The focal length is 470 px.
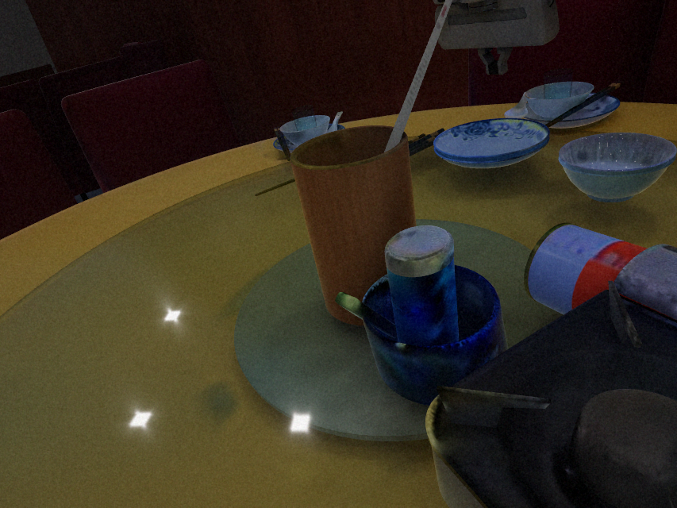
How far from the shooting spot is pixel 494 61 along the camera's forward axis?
788 mm

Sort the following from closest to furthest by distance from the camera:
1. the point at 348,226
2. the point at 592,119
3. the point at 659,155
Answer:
1. the point at 348,226
2. the point at 659,155
3. the point at 592,119

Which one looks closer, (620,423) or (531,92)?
(620,423)

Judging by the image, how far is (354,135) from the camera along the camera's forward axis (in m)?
0.436

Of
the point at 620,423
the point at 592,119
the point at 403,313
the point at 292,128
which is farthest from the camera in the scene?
the point at 292,128

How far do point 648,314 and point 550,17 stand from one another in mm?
542

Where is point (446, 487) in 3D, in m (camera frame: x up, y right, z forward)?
(-0.126, 0.058, 0.257)

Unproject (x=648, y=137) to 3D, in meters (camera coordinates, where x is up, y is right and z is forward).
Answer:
(0.134, 0.359, 0.557)

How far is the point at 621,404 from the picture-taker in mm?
233

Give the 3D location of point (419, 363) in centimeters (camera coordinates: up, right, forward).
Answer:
(-7.5, 5.5, 32.4)

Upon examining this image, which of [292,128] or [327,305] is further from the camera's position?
[292,128]

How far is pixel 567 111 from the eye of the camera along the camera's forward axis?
834 mm

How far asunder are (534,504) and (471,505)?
0.118ft

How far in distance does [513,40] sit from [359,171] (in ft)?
1.674

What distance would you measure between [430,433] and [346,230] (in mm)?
179

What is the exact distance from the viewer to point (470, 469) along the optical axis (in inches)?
8.99

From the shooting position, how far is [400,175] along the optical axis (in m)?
0.375

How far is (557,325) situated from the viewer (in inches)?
11.72

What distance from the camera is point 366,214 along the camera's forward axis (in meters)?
0.373

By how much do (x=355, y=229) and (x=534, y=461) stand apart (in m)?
0.205

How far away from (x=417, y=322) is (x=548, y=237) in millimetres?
125

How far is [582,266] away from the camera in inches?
13.45

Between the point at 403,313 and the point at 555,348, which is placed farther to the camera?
the point at 403,313
